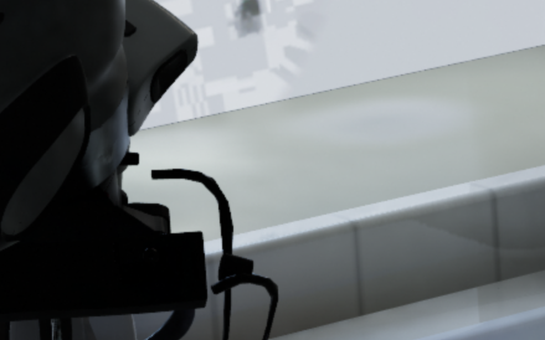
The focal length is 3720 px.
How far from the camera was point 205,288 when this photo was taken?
1.799 metres

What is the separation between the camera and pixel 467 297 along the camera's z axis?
131.74 inches

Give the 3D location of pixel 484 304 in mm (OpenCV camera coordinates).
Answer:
(189, 120, 3319)

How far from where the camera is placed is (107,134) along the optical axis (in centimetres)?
179.8

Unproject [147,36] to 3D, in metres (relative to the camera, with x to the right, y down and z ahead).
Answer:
(-0.062, -0.066, 1.842)

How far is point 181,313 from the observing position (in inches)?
117.51

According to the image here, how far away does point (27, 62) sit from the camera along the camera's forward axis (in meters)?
1.689

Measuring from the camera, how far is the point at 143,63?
5.994ft

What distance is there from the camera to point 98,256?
179.9 cm

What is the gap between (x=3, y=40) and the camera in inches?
66.18

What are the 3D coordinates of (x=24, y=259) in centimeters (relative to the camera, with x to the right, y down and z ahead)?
(-12.0, 4.3, 179.9)

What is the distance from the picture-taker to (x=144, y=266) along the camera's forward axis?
1.798 metres
